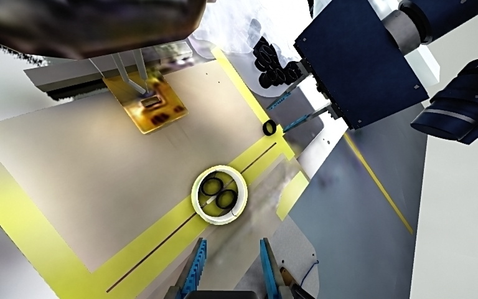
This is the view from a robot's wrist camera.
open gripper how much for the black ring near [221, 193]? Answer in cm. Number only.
3.5
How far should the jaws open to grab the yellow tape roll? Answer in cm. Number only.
8.6
